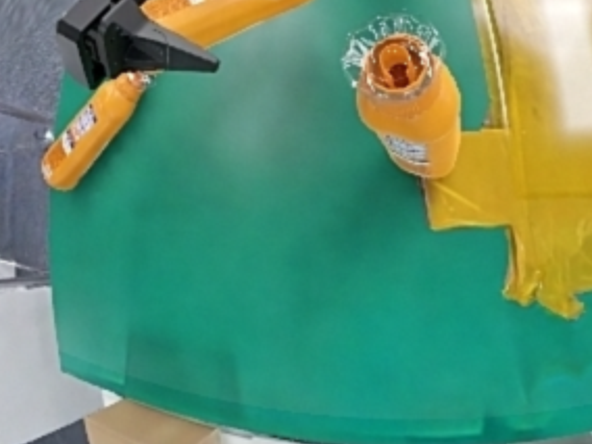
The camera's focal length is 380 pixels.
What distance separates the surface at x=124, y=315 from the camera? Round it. About 26 inches.
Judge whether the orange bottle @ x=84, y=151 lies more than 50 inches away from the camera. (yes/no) No.
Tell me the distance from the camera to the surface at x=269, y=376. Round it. About 22 inches.
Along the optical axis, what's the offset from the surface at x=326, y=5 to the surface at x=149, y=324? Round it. About 4 inches.
